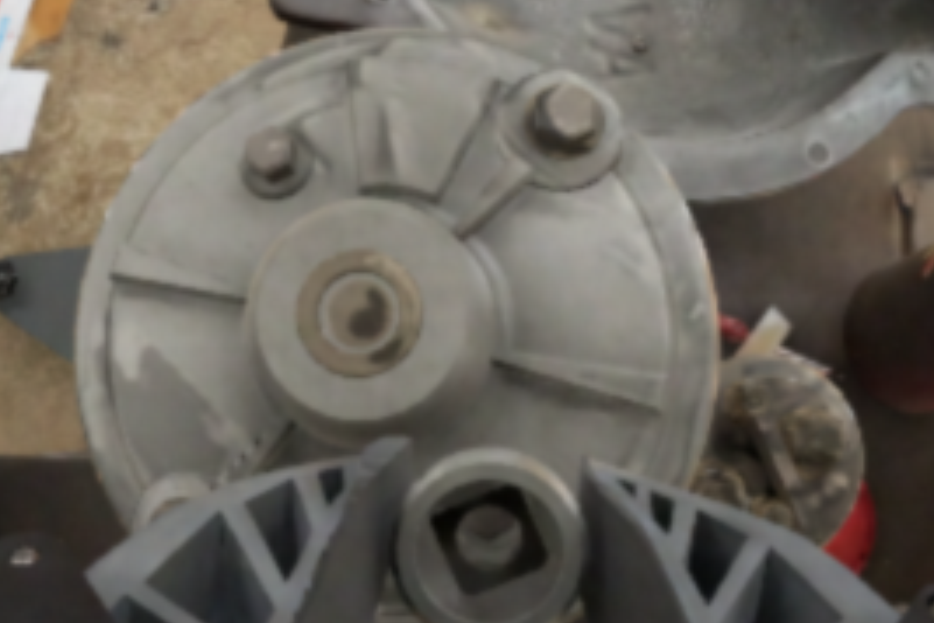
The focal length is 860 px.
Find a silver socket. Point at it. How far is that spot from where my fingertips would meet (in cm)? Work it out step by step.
Where the fingertips would meet: at (489, 518), depth ≈ 12.0 cm
Silver socket: at (446, 596), depth ≈ 9.8 cm
Ahead = object depth − fingertip depth = 9.8 − 12.0 = -2.2 cm
Right of the fingertips ≈ -0.4 cm
Down from the fingertips ≈ 0.3 cm
Total distance = √(ahead² + right² + down²) = √((-2.2)² + (-0.4)² + 0.3²) = 2.3 cm
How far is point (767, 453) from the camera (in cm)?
19.4
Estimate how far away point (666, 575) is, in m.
0.075
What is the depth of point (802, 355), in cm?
55.9
